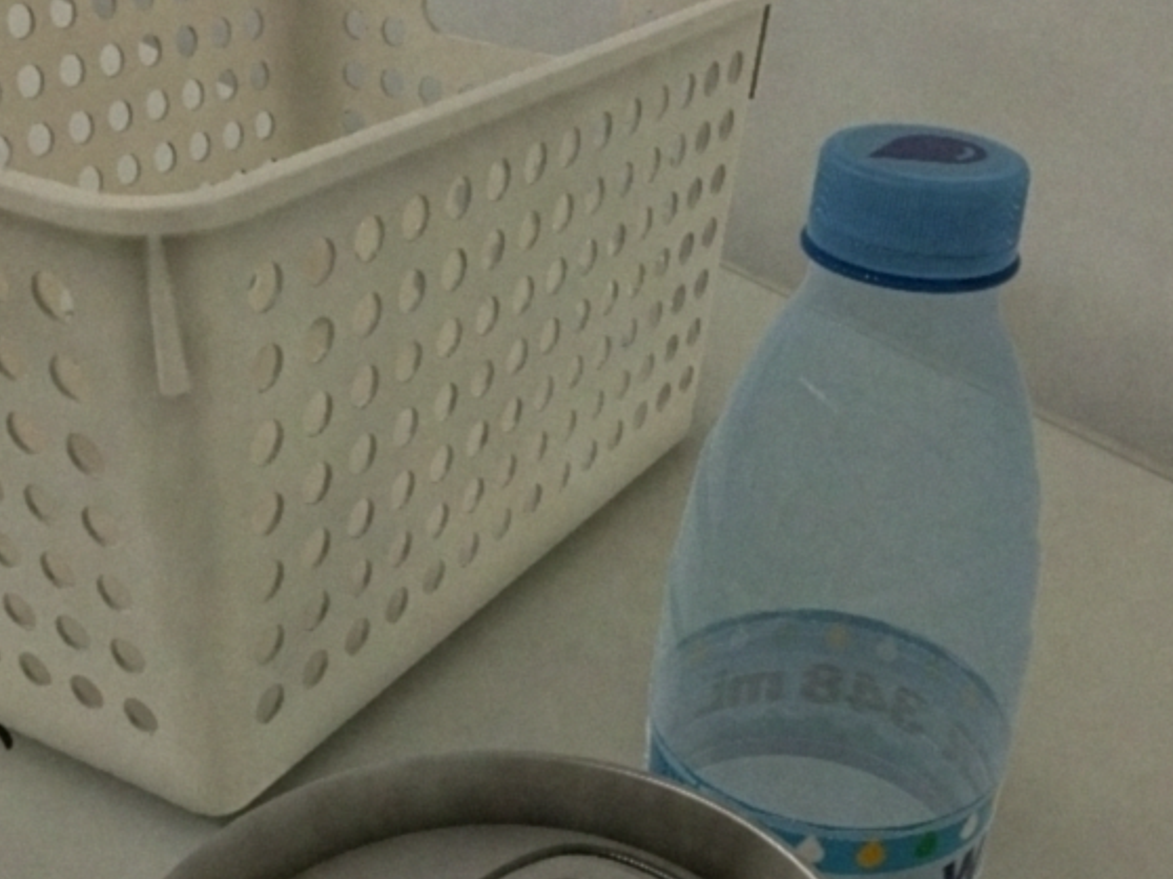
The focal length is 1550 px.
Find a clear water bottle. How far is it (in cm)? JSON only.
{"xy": [862, 545], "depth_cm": 23.0}
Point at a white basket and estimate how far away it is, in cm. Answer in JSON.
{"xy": [244, 541], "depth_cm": 29.7}
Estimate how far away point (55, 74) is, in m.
0.430
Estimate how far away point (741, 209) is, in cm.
61.4
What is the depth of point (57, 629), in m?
0.320
